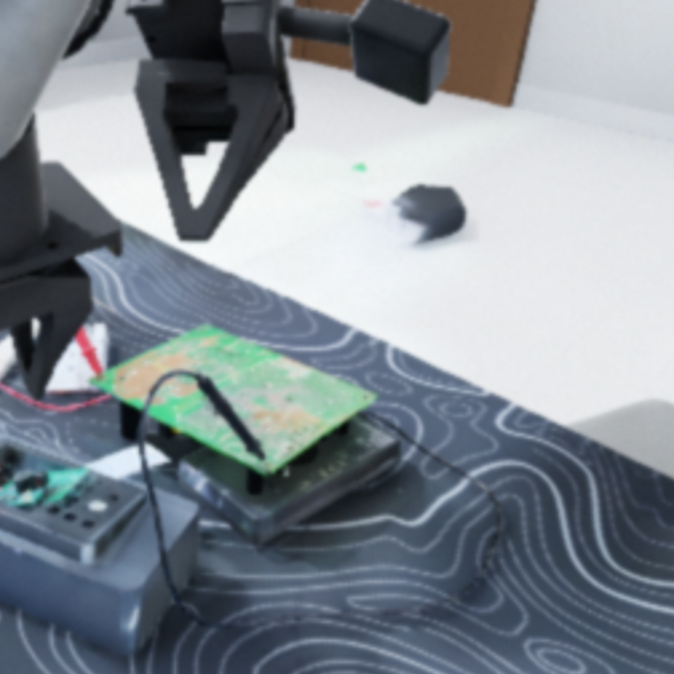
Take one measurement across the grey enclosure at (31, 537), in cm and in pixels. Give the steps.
Actual size ≈ 8.0 cm
Edges: (2, 601), (69, 455)
Size in the image = √((69 − 2)² + (601 − 455)²) = 161 px
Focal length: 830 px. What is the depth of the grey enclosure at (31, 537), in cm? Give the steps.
Depth = focal length × actual size / size in the image = 830 × 8.0 / 161 = 41.2 cm
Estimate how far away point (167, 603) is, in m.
0.413
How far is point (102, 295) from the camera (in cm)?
72.2
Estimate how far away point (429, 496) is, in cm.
50.9
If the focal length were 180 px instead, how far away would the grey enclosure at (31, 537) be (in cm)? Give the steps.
Depth = focal length × actual size / size in the image = 180 × 8.0 / 161 = 8.9 cm
